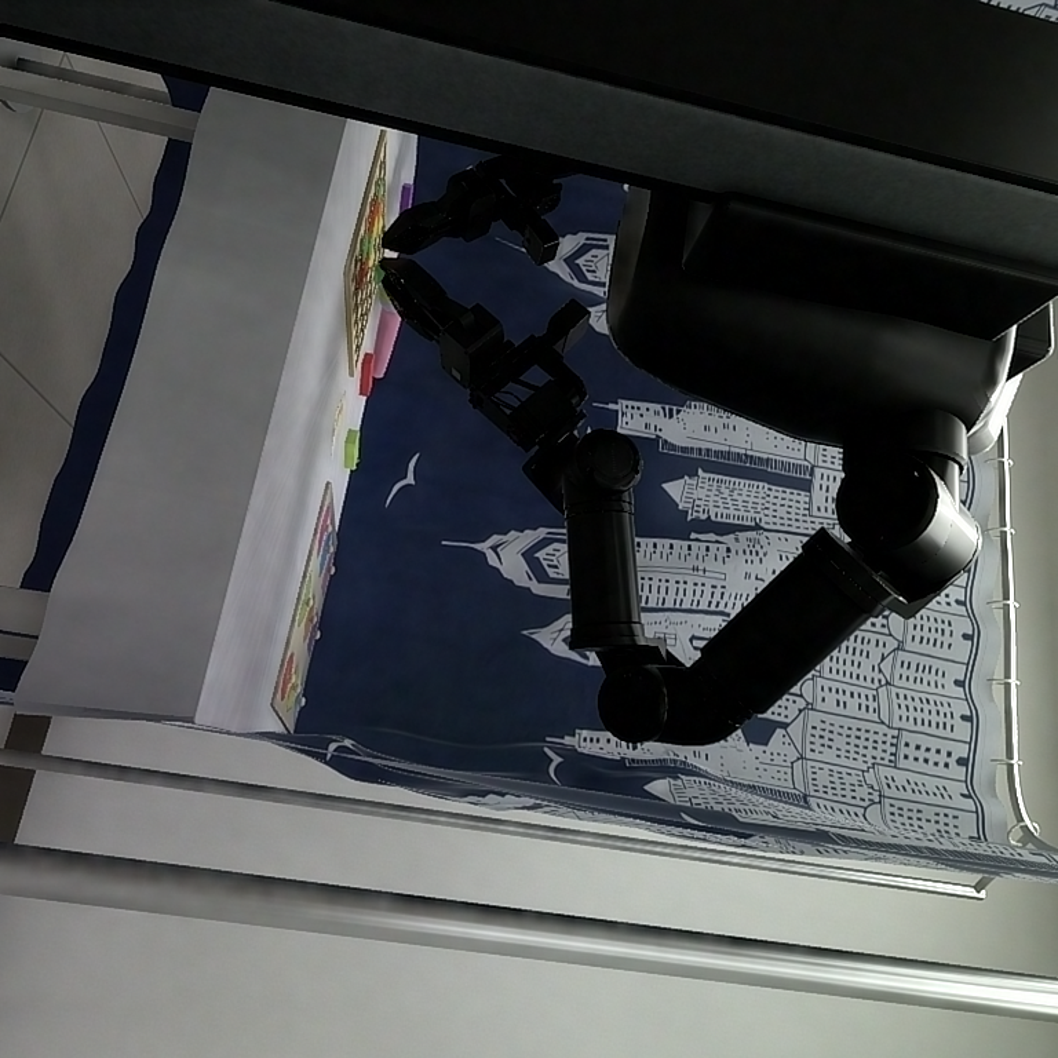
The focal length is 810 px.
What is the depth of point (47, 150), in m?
1.615
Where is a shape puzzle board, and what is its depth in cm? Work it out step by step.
Pixel: (298, 635)
Edge pixels: (282, 723), (334, 513)
Apparent size = √((334 − 282)² + (723 − 513)²) = 216 px
Actual size ≈ 28.4 cm
Distance from the camera = focal length × actual size ÷ apparent size = 810 × 28.4 ÷ 216 = 106.5 cm
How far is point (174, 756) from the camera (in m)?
1.948
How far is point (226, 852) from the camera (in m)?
1.912
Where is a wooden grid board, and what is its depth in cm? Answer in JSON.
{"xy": [356, 338], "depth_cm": 102.8}
